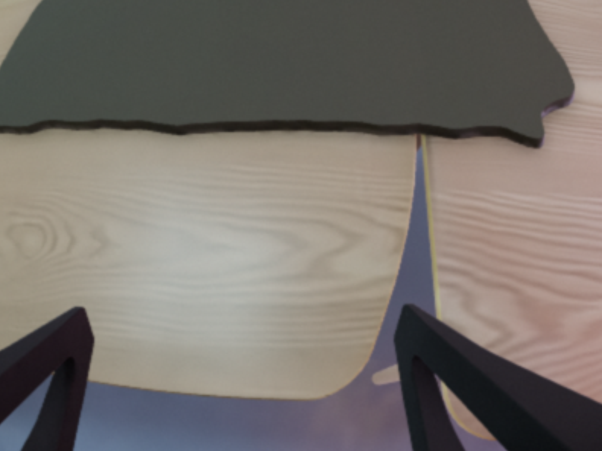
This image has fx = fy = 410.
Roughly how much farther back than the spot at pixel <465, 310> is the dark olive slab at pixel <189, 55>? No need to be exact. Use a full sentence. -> In this image, the dark olive slab at pixel <189, 55> is behind the spot at pixel <465, 310> by roughly 0.07 m.
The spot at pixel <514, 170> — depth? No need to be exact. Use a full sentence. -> The range from the camera to the spot at pixel <514, 170> is 0.28 m.
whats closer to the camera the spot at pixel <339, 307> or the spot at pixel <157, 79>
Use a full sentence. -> Out of the spot at pixel <339, 307> and the spot at pixel <157, 79>, closest to the camera is the spot at pixel <339, 307>.
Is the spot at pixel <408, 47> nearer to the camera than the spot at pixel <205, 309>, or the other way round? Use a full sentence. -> For the spot at pixel <205, 309> versus the spot at pixel <408, 47>, closer to the camera is the spot at pixel <205, 309>.
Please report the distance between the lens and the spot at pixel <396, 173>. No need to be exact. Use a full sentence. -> The distance between the camera and the spot at pixel <396, 173> comes out to 0.29 m.
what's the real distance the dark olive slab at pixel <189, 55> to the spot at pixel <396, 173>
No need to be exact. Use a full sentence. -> Taking depth into account, the dark olive slab at pixel <189, 55> and the spot at pixel <396, 173> are 0.20 m apart.
